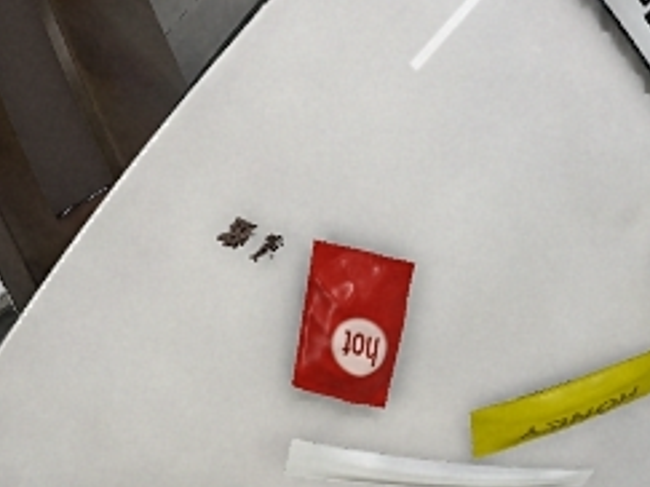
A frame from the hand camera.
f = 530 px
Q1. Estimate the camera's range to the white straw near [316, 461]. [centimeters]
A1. Approximately 21.8 cm.

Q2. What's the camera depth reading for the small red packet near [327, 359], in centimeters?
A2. Approximately 19.1 cm.

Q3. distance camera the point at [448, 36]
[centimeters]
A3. Approximately 17.4 cm.

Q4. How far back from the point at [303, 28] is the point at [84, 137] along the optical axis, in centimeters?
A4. Approximately 21.4 cm.

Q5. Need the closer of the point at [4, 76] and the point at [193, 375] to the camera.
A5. The point at [193, 375].

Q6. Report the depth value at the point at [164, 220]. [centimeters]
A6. Approximately 18.5 cm.

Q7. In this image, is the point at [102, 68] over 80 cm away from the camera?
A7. No.

